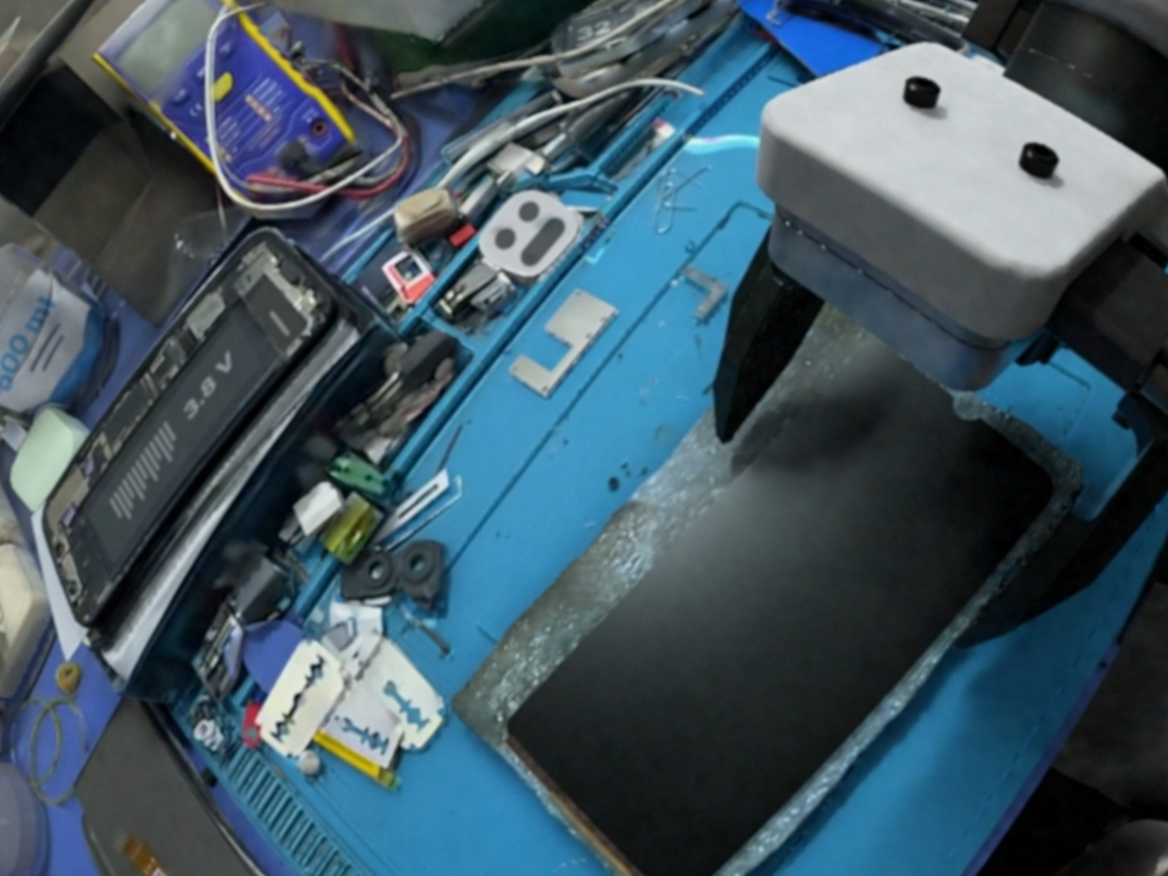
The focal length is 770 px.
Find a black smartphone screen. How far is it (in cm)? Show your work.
Location: (866, 552)
Edges: (582, 829), (973, 419)
Apparent size = sqrt((973 - 582)**2 + (829 - 419)**2) = 567 px
Actual size ~ 16.3 cm
Distance from the camera = focal length * actual size / apparent size = 770 * 16.3 / 567 = 22.1 cm
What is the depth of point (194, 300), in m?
0.245
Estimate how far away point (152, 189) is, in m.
0.281
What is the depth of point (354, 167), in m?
0.299
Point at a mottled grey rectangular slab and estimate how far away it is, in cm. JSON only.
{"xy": [503, 690], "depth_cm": 21.9}
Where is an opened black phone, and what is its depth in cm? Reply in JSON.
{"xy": [132, 493], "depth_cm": 22.4}
